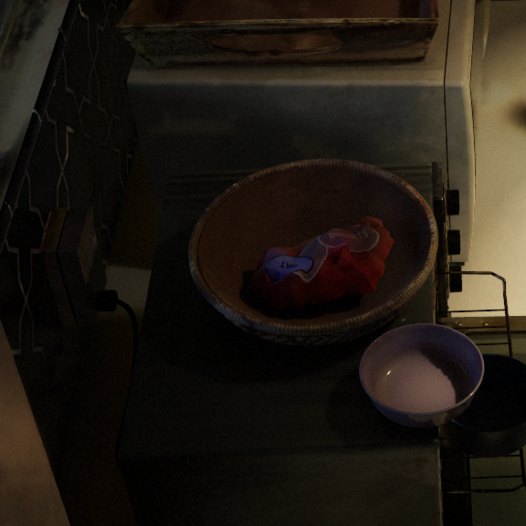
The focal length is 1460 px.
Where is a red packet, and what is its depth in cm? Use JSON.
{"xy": [332, 257], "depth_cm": 144.8}
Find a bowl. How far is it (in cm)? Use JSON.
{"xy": [436, 362], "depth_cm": 141.1}
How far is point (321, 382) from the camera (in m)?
1.403
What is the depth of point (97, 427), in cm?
170.3
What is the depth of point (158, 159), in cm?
176.4
